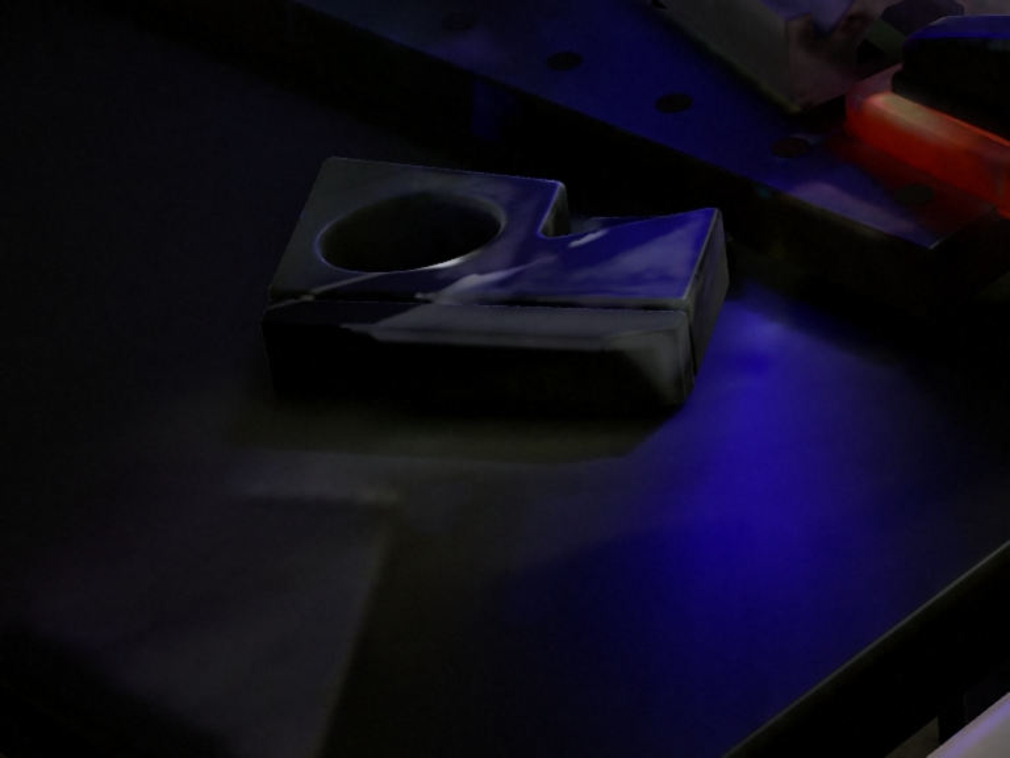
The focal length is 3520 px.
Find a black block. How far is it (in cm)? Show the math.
Location: (447, 263)
Edges: (275, 273), (723, 303)
Span in pixels = √((723 − 275)² + (303 − 273)²) = 449 px
True span ≈ 6.7 cm
Distance from the camera = focal length × true span ÷ span in pixels = 3520 × 6.7 ÷ 449 = 52.5 cm
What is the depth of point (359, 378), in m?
0.520
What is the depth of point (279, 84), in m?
0.609
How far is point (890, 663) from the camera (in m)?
0.461
